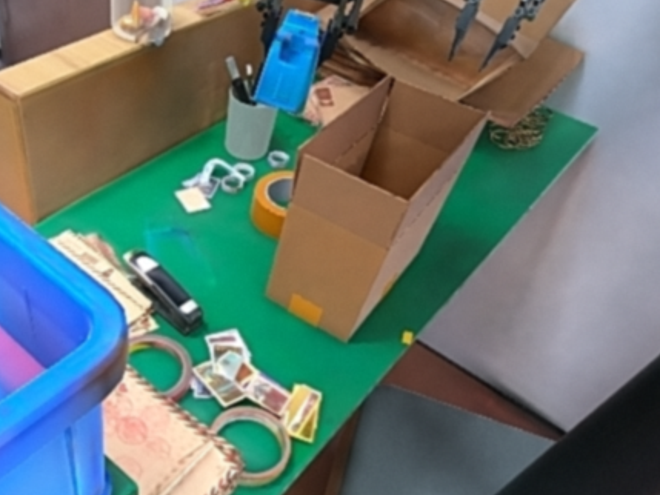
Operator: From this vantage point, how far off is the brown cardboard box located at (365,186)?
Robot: About 24.2 inches
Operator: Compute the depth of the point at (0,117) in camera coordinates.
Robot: About 27.3 inches
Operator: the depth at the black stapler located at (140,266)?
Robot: About 26.6 inches
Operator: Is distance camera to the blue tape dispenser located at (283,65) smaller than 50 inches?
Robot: Yes
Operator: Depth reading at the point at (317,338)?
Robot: About 28.7 inches
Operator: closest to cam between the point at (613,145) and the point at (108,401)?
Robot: The point at (108,401)
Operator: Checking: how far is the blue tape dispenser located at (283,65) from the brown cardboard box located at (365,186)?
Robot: About 5.6 inches
